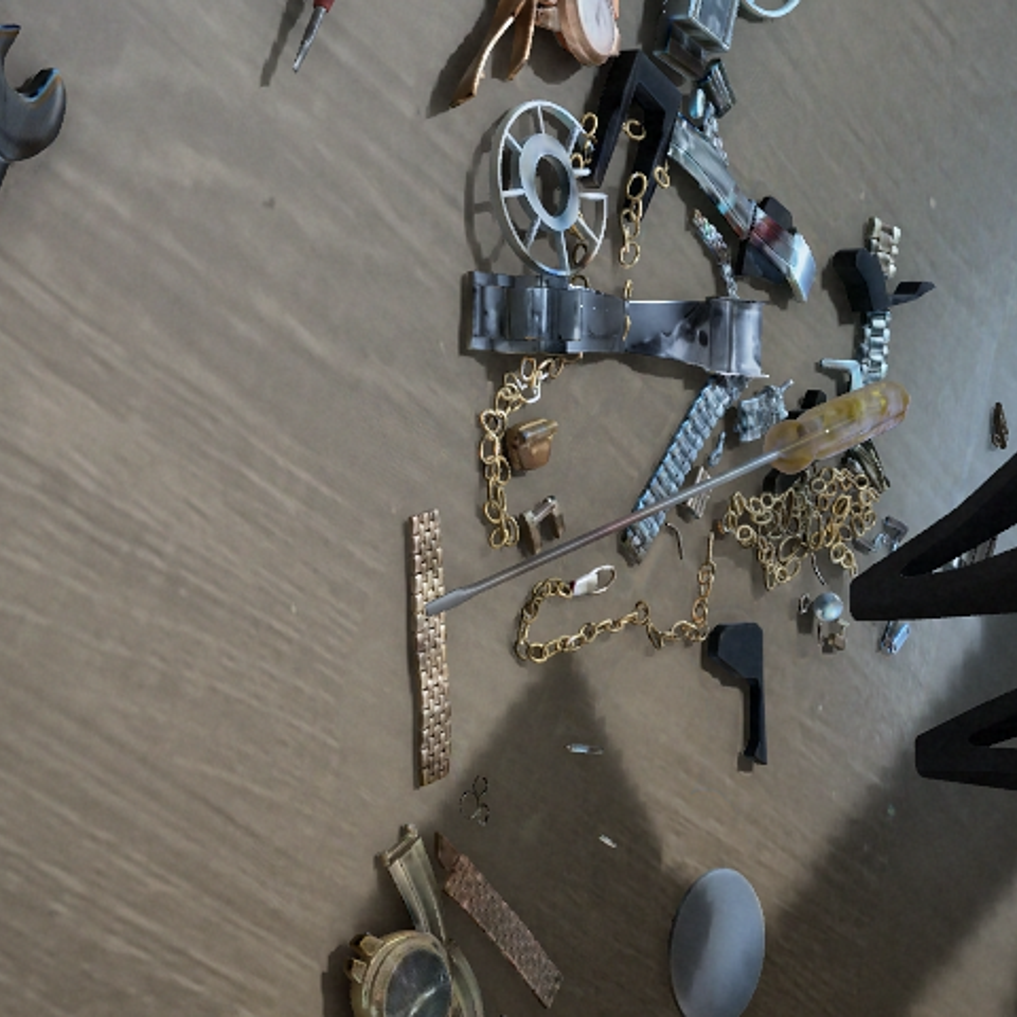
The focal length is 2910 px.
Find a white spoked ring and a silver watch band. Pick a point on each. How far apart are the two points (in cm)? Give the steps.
White spoked ring: pixel (556, 151), depth ~ 73.8 cm
Silver watch band: pixel (541, 301), depth ~ 72.5 cm
Offset across the image ~ 3.9 cm
Depth offset = 73.8 - 72.5 = 1.3 cm
Total distance = sqrt(offset across the image**2 + depth offset**2) = sqrt(3.9**2 + 1.3**2) = 4.1 cm
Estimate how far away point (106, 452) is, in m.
0.634
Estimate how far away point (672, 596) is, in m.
0.788
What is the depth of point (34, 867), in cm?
62.1
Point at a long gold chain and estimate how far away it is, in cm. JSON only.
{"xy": [732, 520], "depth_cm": 80.6}
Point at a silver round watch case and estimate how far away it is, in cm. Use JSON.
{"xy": [712, 962], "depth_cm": 80.1}
